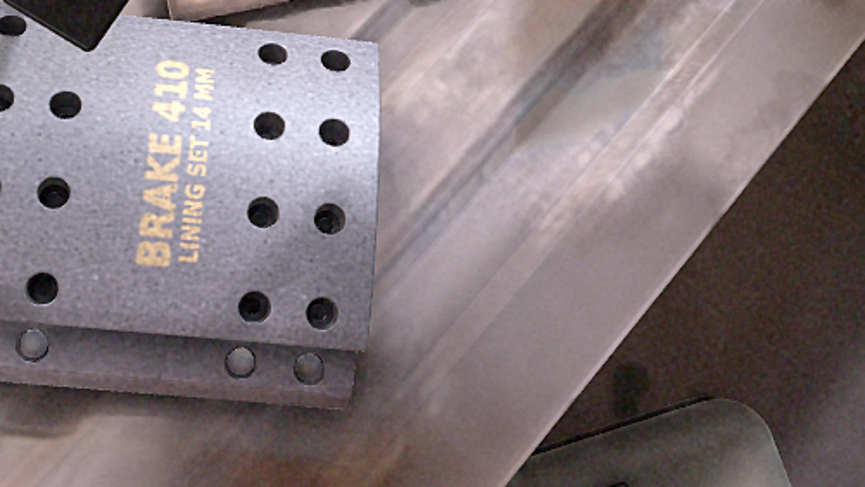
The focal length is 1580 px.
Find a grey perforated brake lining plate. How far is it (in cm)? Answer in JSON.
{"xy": [189, 99], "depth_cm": 73.2}
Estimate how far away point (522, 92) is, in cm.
80.3
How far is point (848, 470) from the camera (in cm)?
140.9
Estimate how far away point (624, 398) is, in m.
1.40
